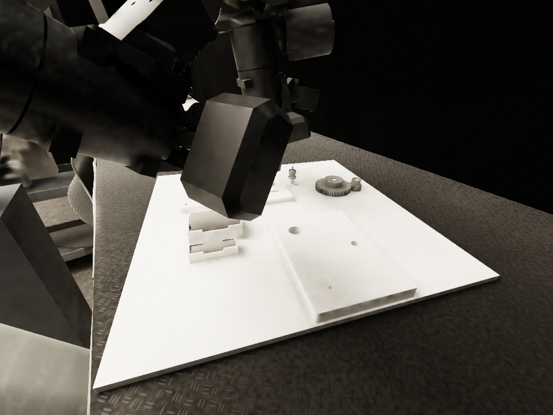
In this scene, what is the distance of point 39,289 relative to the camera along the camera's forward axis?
17.49 inches

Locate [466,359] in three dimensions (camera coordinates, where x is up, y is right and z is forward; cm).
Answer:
(-12.2, 15.2, 19.6)

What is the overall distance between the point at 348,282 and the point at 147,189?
386mm

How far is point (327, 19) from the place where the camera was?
11.98 inches

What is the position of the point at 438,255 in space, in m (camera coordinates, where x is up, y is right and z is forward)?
(-0.057, 0.193, 0.293)

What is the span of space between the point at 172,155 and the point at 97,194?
371 millimetres

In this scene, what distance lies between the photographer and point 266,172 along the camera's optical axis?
0.127 metres

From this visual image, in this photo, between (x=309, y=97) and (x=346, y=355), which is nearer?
(x=346, y=355)

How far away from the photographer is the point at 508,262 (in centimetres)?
29.3

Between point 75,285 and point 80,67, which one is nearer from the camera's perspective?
point 80,67

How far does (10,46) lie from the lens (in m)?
0.091

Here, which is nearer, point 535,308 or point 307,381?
point 307,381

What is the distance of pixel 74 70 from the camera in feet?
0.352

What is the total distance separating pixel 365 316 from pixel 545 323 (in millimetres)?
164

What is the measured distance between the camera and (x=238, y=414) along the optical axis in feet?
0.544

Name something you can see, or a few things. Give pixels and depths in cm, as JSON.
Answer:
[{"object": "grey round disc", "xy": [328, 189], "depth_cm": 42.4}, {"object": "white task board", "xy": [284, 285], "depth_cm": 25.3}]

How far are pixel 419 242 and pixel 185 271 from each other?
11.19 inches

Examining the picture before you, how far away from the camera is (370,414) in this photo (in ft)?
0.543
